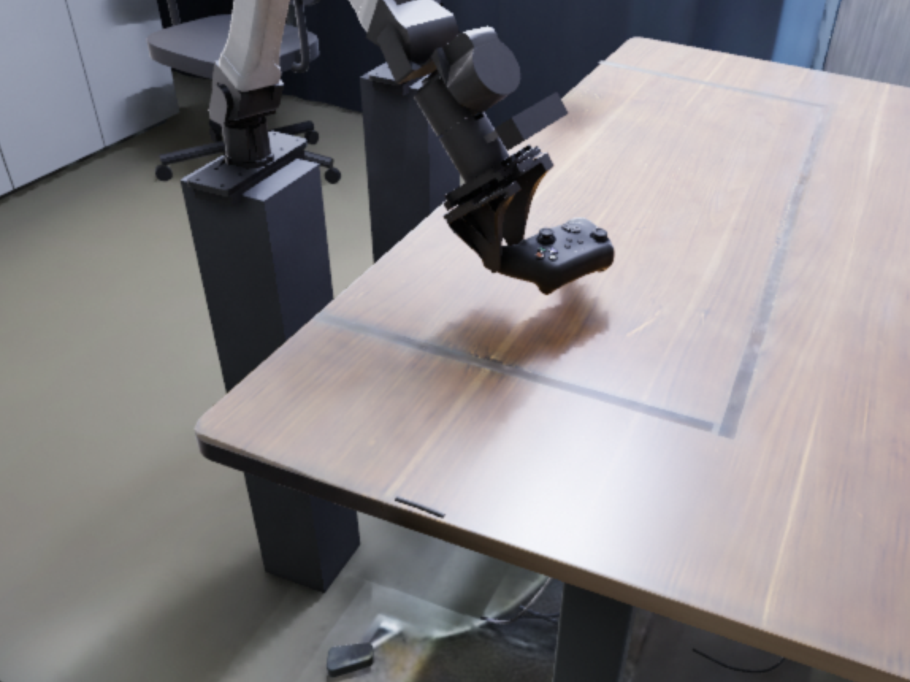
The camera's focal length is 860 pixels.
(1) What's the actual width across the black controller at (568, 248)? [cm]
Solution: 6.9 centimetres, roughly.
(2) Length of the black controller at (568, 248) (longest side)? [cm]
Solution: It's about 12.6 centimetres long.
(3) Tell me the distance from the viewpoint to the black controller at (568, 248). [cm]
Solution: That's 97.6 centimetres.
